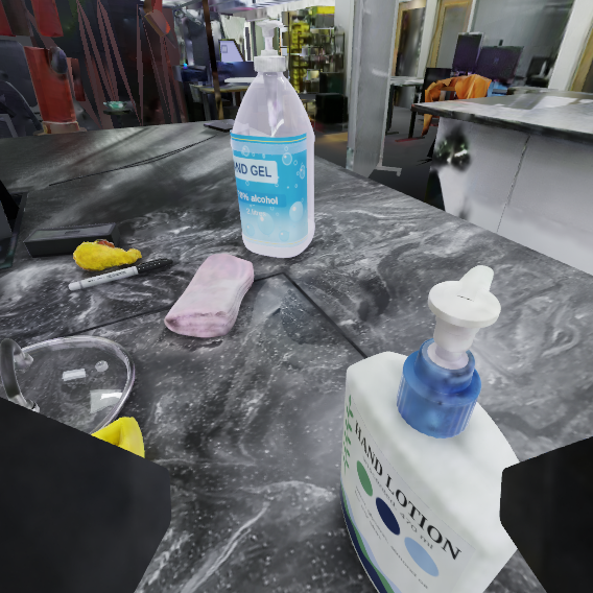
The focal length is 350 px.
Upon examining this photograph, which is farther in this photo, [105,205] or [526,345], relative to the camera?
[105,205]

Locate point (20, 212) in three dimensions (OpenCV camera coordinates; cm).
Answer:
(-54.1, -17.0, 72.9)

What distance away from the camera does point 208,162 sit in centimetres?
102.0

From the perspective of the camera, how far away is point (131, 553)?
0.06m

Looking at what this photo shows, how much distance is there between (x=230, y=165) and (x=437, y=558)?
3.285 ft

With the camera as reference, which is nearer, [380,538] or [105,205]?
[380,538]

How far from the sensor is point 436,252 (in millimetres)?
563

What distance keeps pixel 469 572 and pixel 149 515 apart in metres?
0.13

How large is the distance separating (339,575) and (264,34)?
21.21 inches

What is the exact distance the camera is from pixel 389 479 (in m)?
0.15

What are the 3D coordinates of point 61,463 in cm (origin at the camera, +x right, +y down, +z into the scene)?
(-2.8, 2.0, 4.5)

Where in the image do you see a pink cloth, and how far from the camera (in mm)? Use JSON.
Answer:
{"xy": [219, 291], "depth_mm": 438}

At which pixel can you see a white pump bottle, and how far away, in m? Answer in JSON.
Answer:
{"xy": [388, 490], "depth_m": 0.157}

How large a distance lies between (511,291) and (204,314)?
1.323 feet

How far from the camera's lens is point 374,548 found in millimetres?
198

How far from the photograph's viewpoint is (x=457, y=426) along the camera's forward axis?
13.4 centimetres

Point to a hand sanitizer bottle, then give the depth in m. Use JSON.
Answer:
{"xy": [260, 121], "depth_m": 0.448}

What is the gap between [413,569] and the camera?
164 millimetres

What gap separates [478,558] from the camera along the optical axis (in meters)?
0.12

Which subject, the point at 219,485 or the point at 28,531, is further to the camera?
the point at 219,485
